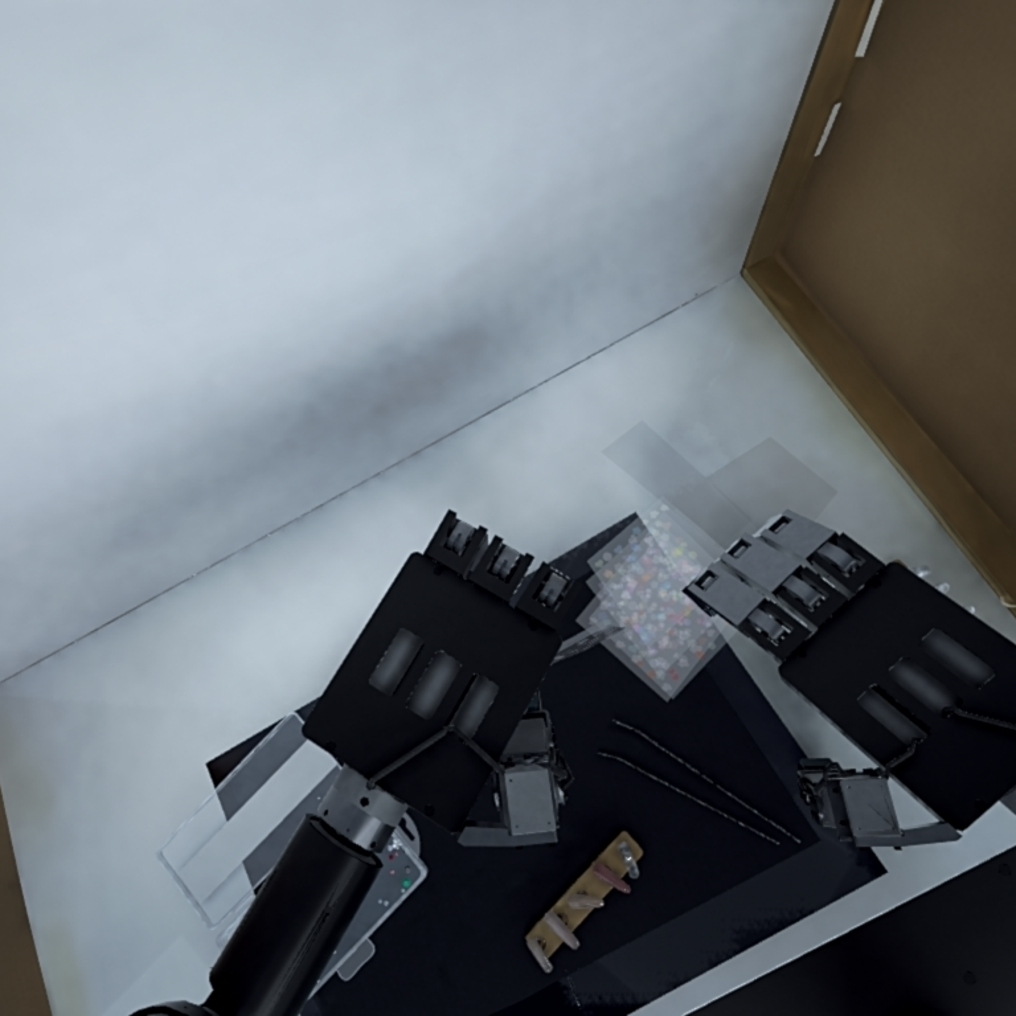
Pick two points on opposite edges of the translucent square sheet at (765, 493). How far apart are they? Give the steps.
Real size ≈ 7.1 cm
Edges: (744, 515), (799, 460)
Size in the image = sqrt((799 - 744)^2 + (515 - 460)^2) = 78 px
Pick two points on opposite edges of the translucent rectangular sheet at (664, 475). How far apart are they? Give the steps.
Real size ≈ 13.3 cm
Edges: (621, 436), (732, 536)
Size in the image = sqrt((732 - 621)^2 + (536 - 436)^2) = 149 px
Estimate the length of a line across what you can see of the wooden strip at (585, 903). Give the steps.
Real size ≈ 11.5 cm
Edges: (535, 958), (639, 846)
Size in the image = sqrt((639 - 535)^2 + (958 - 846)^2) = 153 px
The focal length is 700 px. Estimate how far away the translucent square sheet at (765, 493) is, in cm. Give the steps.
Depth = focal length * real size / size in the image = 700 * 7.1 / 78 = 63.7 cm
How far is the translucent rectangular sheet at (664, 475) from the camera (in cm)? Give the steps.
Depth = focal length * real size / size in the image = 700 * 13.3 / 149 = 62.5 cm
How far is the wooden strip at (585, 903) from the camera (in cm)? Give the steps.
Depth = focal length * real size / size in the image = 700 * 11.5 / 153 = 52.6 cm
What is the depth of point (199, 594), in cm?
69.2
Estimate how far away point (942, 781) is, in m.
0.392
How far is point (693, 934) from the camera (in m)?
0.534
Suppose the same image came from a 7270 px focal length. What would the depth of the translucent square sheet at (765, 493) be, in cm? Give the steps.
Depth = focal length * real size / size in the image = 7270 * 7.1 / 78 = 661.8 cm
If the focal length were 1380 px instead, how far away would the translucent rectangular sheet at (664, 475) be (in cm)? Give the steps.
Depth = focal length * real size / size in the image = 1380 * 13.3 / 149 = 123.2 cm
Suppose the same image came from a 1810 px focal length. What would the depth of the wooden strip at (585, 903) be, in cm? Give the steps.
Depth = focal length * real size / size in the image = 1810 * 11.5 / 153 = 136.0 cm
